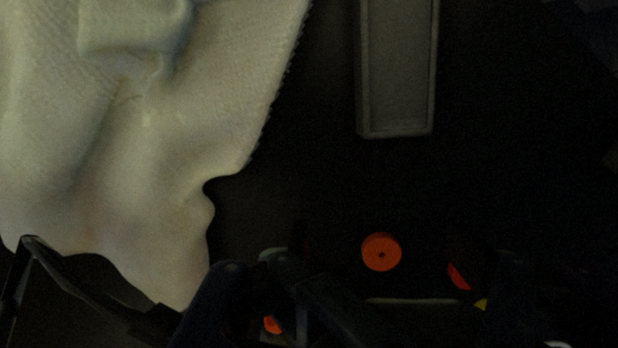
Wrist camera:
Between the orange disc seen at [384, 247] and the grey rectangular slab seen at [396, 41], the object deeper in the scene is the orange disc.
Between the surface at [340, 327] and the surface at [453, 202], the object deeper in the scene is the surface at [453, 202].
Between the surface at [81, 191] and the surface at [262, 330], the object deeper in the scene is the surface at [262, 330].
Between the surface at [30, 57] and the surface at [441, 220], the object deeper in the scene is the surface at [441, 220].
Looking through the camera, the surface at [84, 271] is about 276 millimeters away.
